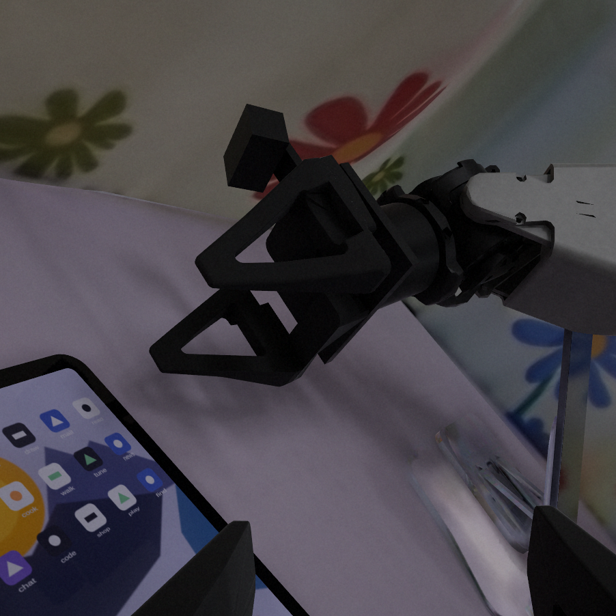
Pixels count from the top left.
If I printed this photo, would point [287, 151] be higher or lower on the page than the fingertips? higher
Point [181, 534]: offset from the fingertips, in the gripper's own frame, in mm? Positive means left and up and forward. (88, -127, 139)
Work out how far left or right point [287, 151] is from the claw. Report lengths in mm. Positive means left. 53
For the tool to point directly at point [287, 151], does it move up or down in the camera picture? up
